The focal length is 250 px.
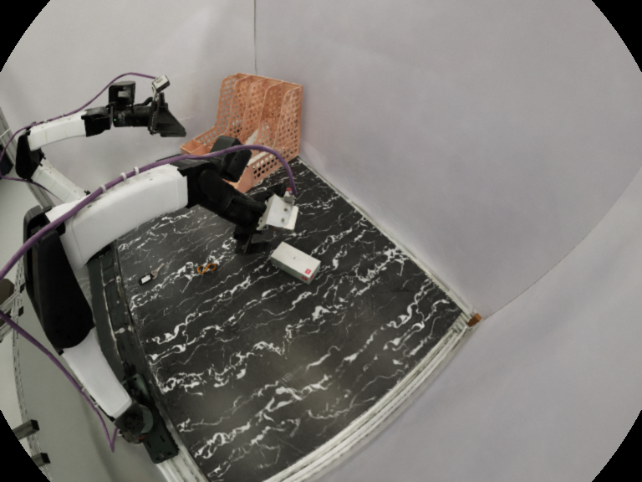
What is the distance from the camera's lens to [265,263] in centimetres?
61.7

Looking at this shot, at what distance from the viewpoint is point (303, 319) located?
0.54 m

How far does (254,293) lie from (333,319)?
19.2 cm

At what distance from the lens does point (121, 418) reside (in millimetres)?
236

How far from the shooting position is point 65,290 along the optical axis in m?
0.14

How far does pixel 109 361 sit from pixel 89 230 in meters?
0.48

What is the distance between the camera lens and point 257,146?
28.7cm

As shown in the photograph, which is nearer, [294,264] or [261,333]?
[261,333]

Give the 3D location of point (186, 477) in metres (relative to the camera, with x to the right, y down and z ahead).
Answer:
(-0.271, 0.478, 0.288)

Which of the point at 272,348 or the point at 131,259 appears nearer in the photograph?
the point at 272,348

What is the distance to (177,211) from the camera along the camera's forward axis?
70.4cm

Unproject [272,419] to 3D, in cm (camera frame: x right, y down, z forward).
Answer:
(-9.4, 35.0, 39.7)

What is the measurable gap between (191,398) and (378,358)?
1.348 feet

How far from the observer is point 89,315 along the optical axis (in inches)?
6.75

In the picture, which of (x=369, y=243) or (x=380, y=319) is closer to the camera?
(x=380, y=319)

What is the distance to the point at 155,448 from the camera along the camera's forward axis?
0.988ft

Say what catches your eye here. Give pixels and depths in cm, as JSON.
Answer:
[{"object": "orange divided organizer box", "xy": [279, 105], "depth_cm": 81.0}]

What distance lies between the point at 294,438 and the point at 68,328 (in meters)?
0.42
